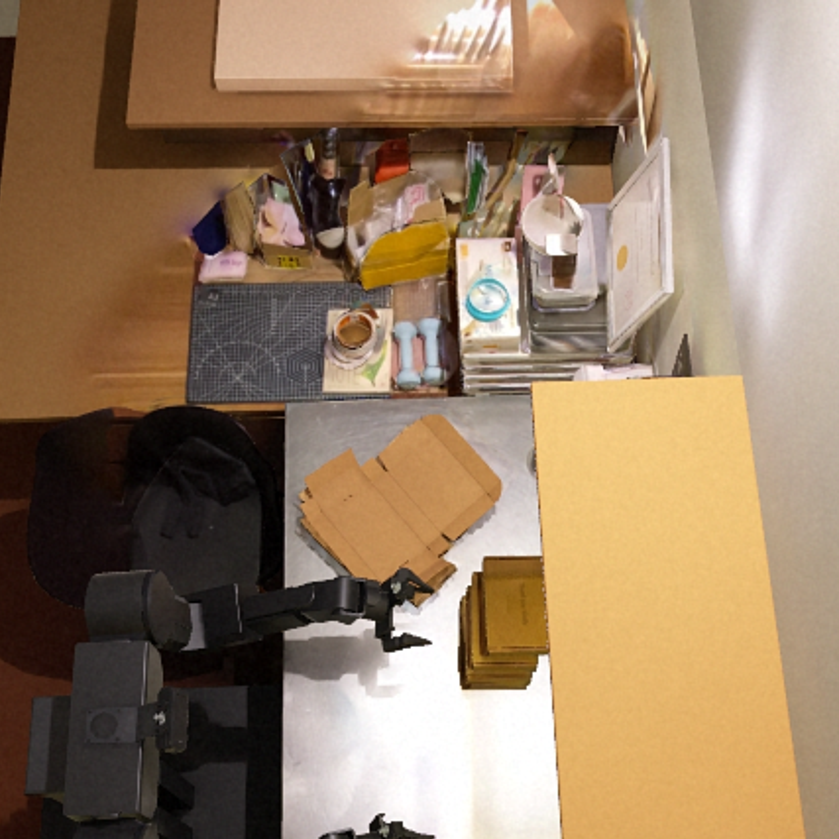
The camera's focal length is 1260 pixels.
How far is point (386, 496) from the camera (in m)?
2.588
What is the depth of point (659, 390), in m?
1.844
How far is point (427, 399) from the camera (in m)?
2.697
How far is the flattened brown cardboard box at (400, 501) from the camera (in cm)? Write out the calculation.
Actual size ≈ 35.2 cm
Edges: (336, 555), (468, 444)
Size in pixels = √((468 - 336)² + (555 - 444)²) = 172 px
Distance = focal length · actual size / size in pixels = 1260 · 35.2 / 172 = 257.9 cm
